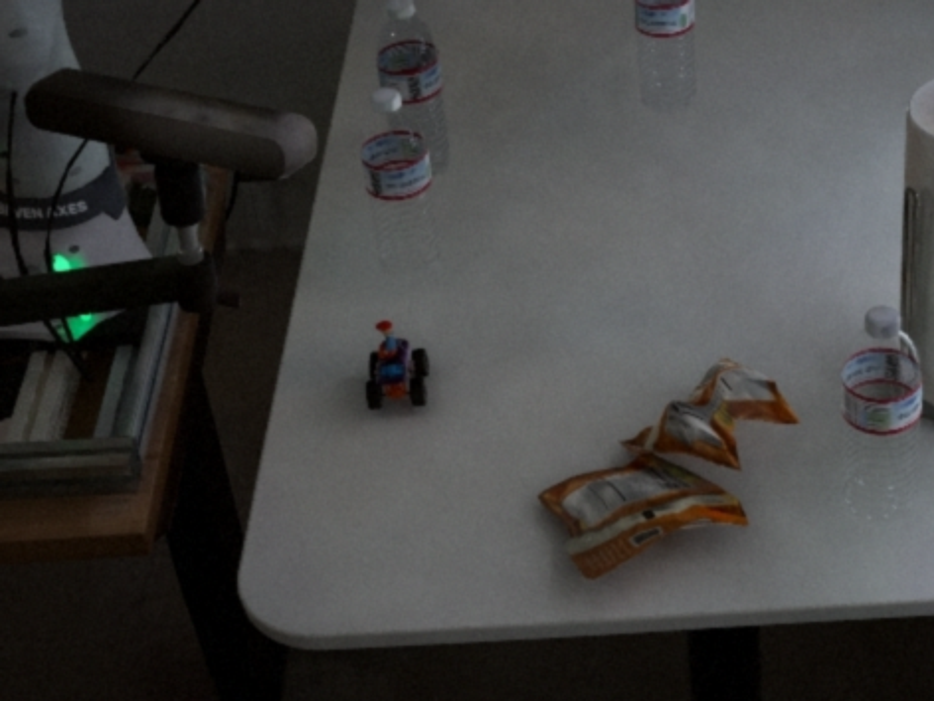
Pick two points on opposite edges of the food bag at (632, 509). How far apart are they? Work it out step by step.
Actual size ≈ 13.0 cm
Edge pixels: (569, 532), (712, 482)
Size in the image = √((712 - 569)² + (532 - 482)²) = 151 px
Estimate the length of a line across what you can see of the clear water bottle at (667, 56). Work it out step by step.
Actual size ≈ 5.9 cm
Edge pixels: (639, 57), (694, 56)
Size in the image = √((694 - 639)² + (57 - 56)²) = 55 px
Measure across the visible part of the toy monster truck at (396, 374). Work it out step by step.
Actual size ≈ 5.6 cm
Edge pixels: (370, 374), (429, 374)
Size in the image = 429 - 370 = 59 px
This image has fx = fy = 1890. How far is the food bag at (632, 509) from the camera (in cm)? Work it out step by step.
Distance from the camera = focal length · actual size / size in the image = 1890 · 13.0 / 151 = 162.7 cm
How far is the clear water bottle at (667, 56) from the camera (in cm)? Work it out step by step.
Distance from the camera = focal length · actual size / size in the image = 1890 · 5.9 / 55 = 202.7 cm
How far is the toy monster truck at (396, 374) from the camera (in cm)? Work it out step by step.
Distance from the camera = focal length · actual size / size in the image = 1890 · 5.6 / 59 = 179.4 cm
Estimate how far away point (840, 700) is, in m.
2.388
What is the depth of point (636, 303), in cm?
181.8
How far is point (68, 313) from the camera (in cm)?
115.5
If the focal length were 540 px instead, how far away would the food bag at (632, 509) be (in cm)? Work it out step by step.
Distance from the camera = focal length · actual size / size in the image = 540 · 13.0 / 151 = 46.5 cm
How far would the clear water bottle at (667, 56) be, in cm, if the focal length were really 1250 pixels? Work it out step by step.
Distance from the camera = focal length · actual size / size in the image = 1250 · 5.9 / 55 = 134.1 cm
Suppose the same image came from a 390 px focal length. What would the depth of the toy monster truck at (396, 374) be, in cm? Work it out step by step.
Distance from the camera = focal length · actual size / size in the image = 390 · 5.6 / 59 = 37.0 cm
